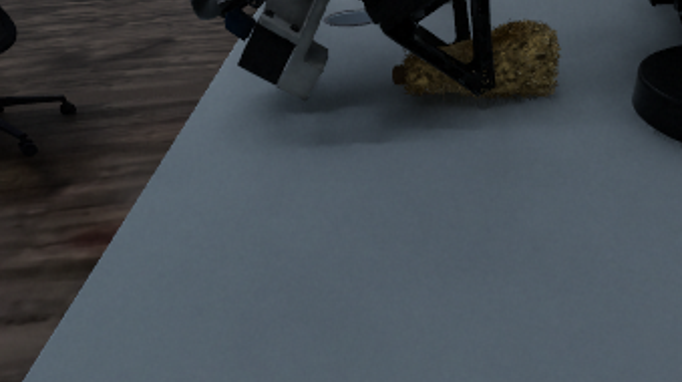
The distance between the lens and the spot at pixel (310,161) is 276 mm.
Measured in 3D, the distance from the spot at pixel (25,350) to the spot at pixel (216,332) is 1362 mm.
From where the picture was taken, the spot at pixel (232,179) is about 270 mm away.
Subtracting the depth of the spot at pixel (666,236) from that of the spot at pixel (25,350) gives 1121 mm.
Measured from the camera, the closer of the spot at pixel (419,135) and the spot at pixel (216,332) is the spot at pixel (216,332).
The estimated distance from the spot at pixel (666,236) to the spot at pixel (310,161) is 173 mm.
The distance of the spot at pixel (37,272) from the spot at pixel (232,179) is about 1542 mm.
